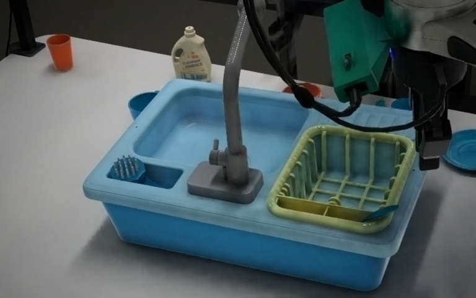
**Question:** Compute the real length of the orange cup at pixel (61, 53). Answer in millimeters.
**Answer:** 64 millimeters

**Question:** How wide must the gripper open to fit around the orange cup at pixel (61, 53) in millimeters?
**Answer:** 36 millimeters

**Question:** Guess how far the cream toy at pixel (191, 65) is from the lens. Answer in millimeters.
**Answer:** 1405 millimeters

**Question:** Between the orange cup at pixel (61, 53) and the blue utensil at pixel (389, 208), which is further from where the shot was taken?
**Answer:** The orange cup

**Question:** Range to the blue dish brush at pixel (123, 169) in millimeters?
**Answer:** 1069 millimeters

